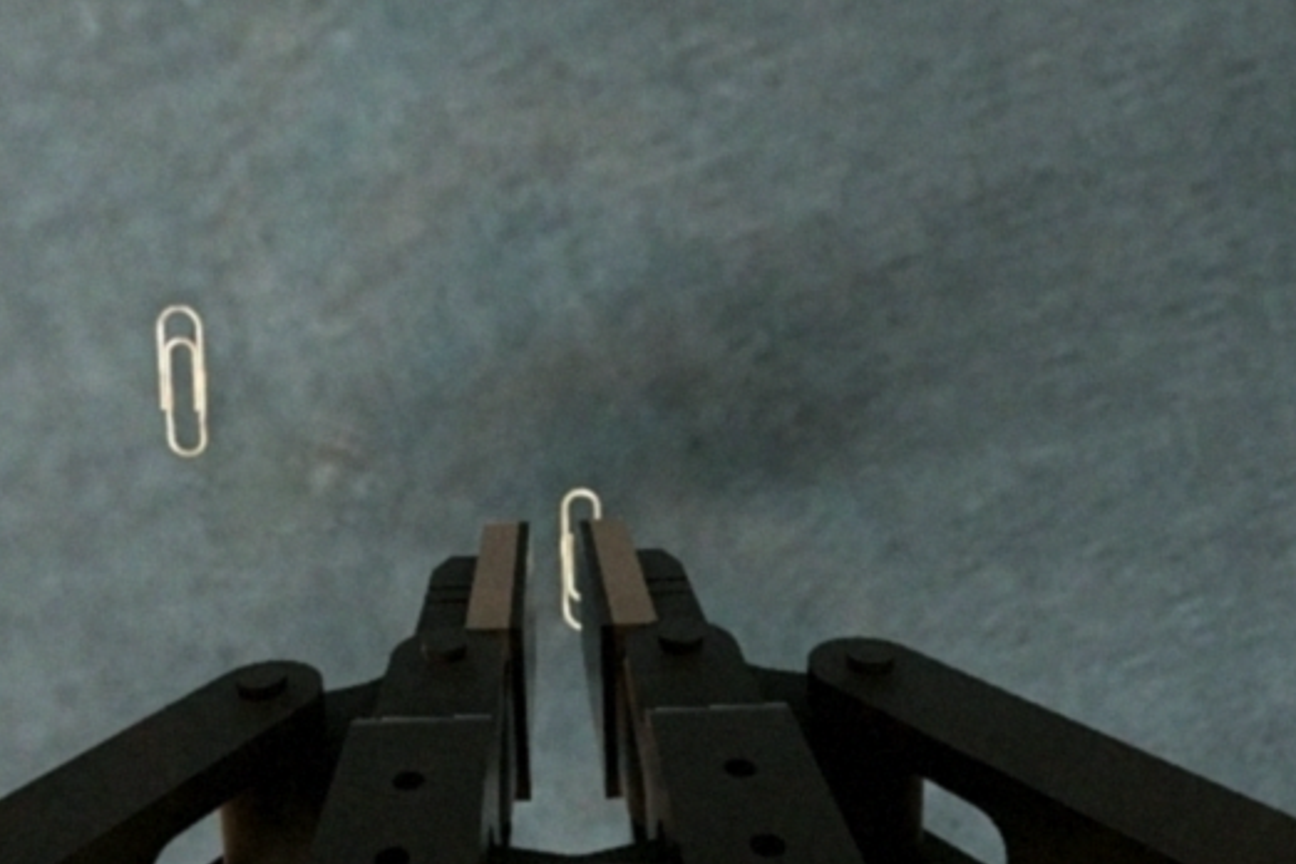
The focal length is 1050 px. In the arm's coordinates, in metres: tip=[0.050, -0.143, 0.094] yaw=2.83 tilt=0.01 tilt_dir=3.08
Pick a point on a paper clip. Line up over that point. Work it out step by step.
Paper clip: at (202, 386)
Spot straight below the gripper: (548, 489)
Offset right in the picture ≈ -0.063 m
Offset up in the picture ≈ 0.024 m
Picture right, in the arm's axes = (cos(yaw), sin(yaw)) = (cos(2.83), sin(2.83)) = (-0.952, 0.307)
Picture up, in the arm's axes = (-sin(yaw), cos(yaw)) = (-0.307, -0.952)
Move = offset right × picture right + offset up × picture up = -0.063 × (-0.952, 0.307) + 0.024 × (-0.307, -0.952) = (0.053, -0.042) m
New position = tip + move = (0.050, -0.143) + (0.053, -0.042) = (0.103, -0.185) m
Distance to move = √(0.053² + (-0.042)²) = 0.068 m
Lined up before the move (within 0.02 m)? 0.068 ≥ 0.02, so no
